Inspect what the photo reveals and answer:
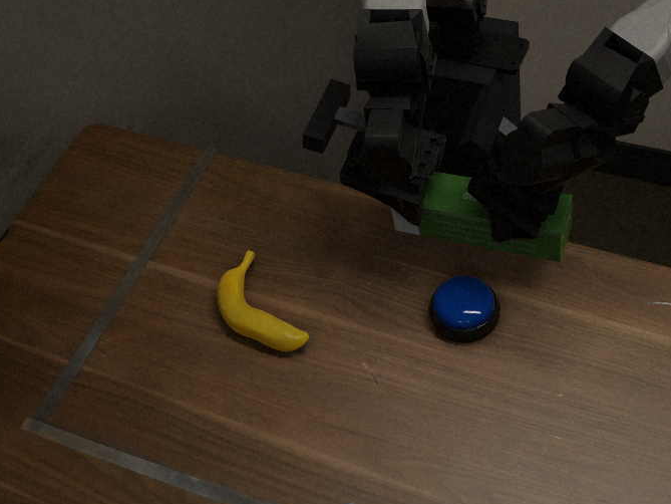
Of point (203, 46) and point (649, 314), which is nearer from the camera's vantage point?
point (649, 314)

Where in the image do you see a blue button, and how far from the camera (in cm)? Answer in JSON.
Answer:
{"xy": [462, 310], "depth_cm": 118.4}

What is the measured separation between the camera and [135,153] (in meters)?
1.491

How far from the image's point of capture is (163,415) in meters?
1.215

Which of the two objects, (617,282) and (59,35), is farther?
(59,35)

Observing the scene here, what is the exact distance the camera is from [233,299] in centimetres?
125.7

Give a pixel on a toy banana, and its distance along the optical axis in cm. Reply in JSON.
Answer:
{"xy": [263, 330], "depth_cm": 122.1}

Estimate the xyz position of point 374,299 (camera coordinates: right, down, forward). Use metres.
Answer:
(0.050, 0.061, 1.263)

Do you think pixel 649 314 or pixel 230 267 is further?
pixel 230 267

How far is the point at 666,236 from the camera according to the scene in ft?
7.570

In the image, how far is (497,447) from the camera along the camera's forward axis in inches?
43.96

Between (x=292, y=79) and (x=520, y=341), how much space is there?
1.092m

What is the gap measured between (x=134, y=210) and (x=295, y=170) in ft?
2.807

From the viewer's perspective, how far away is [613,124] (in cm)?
98.0

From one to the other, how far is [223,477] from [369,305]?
0.283m

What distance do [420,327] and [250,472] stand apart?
274 millimetres

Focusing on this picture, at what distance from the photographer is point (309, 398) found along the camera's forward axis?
119.5 cm

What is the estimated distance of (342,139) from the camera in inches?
95.77

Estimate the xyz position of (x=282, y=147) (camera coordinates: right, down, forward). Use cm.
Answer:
(-11.6, -22.9, 216.0)
